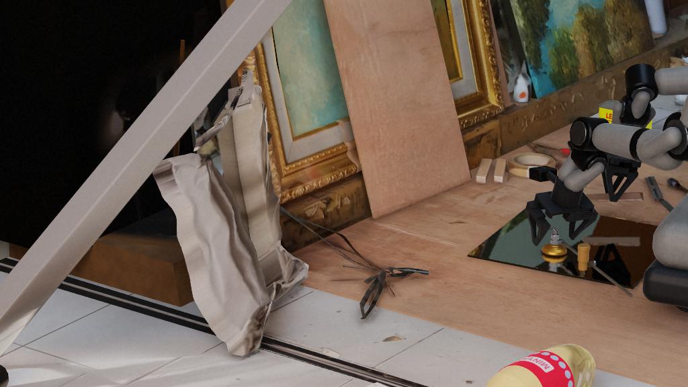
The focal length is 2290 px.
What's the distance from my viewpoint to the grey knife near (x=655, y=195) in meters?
4.84 metres.
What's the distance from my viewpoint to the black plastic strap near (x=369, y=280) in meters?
4.31 metres.
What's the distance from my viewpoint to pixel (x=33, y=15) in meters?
4.12 metres.
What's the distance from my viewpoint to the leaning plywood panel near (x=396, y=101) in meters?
4.76 metres.
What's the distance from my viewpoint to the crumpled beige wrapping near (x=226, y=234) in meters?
4.02 metres.
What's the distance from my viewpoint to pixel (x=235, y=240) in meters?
4.04 metres.
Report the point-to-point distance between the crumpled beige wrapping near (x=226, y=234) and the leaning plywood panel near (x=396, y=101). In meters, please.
0.85 metres.
